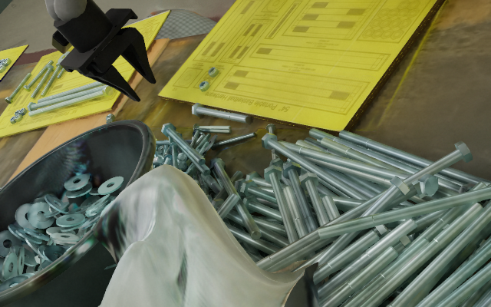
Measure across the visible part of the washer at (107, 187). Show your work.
Actual size ≈ 3.0 cm
Endpoints: (98, 192), (124, 179)
Size in the image = √((124 - 98)² + (192 - 179)²) = 29 px
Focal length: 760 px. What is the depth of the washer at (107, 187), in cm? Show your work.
Depth = focal length × actual size / size in the image = 760 × 3.0 / 29 = 78.6 cm
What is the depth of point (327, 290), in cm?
58.7
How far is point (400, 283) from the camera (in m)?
0.551
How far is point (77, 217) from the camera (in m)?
0.796
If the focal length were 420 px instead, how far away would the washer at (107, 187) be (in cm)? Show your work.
Depth = focal length × actual size / size in the image = 420 × 3.0 / 29 = 43.4 cm
